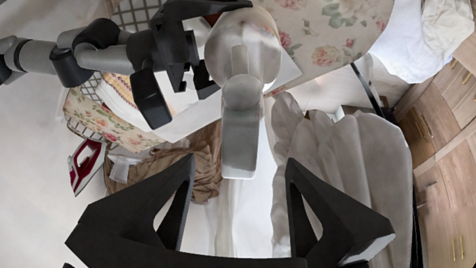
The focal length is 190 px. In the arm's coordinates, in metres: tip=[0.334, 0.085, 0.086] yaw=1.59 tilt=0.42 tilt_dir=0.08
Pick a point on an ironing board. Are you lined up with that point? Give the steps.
Ironing board: pixel (332, 10)
Spot straight below the gripper: (241, 131)
Gap right in the image ≈ 0.156 m
Gap up in the image ≈ 0.013 m
Image right, in the arm's axes = (cos(yaw), sin(yaw)) = (cos(1.59), sin(1.59)) = (-0.019, 1.000)
Image up, in the arm's axes = (-sin(yaw), cos(yaw)) = (-1.000, -0.019)
Move = gap right · image right + gap up · image up = 0.156 · (-0.019, 1.000) + 0.013 · (-1.000, -0.019) = (-0.016, 0.156) m
Target = tip + move = (0.334, 0.085) + (-0.016, 0.156) = (0.318, 0.241) m
Distance to move = √((-0.016)² + 0.156²) = 0.157 m
Lined up (within 0.02 m)? 0.157 ≥ 0.02, so no
